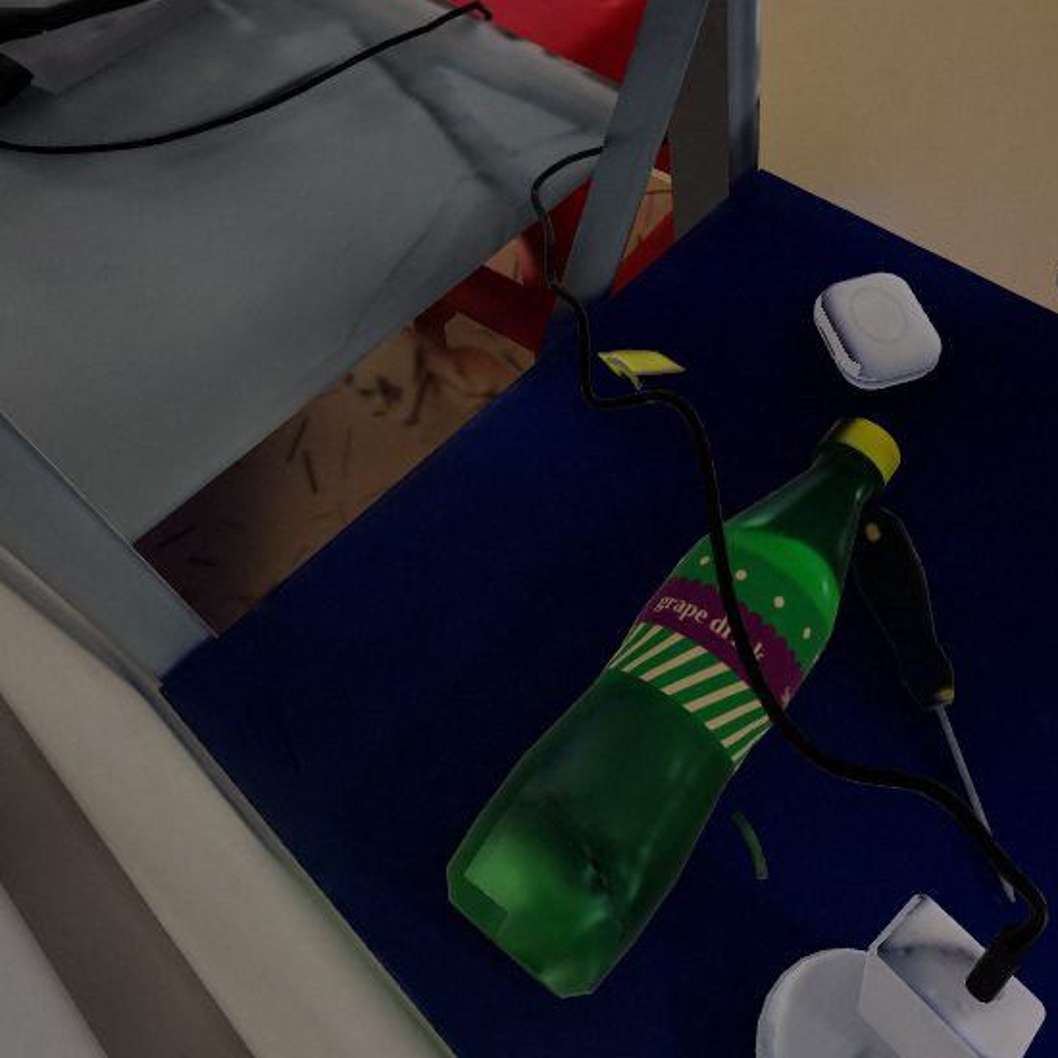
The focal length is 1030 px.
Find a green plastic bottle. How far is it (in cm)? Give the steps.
Pixel: (653, 753)
Edge pixels: (565, 713), (707, 820)
Apparent size = √((707 - 565)² + (820 - 713)²) = 178 px
Physical size ≈ 5.8 cm
Depth = focal length · physical size / apparent size = 1030 · 5.8 / 178 = 33.6 cm
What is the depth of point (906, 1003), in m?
0.272
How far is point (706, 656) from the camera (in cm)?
34.7
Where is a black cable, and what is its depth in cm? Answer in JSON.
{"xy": [985, 989], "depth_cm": 26.3}
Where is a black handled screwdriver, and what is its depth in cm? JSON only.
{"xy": [916, 643], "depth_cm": 38.6}
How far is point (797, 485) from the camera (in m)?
0.399
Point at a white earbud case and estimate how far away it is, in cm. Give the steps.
Pixel: (864, 329)
Edge pixels: (831, 353), (921, 308)
Apparent size = √((921 - 831)² + (353 - 308)²) = 101 px
Physical size ≈ 4.6 cm
Depth = focal length · physical size / apparent size = 1030 · 4.6 / 101 = 46.9 cm
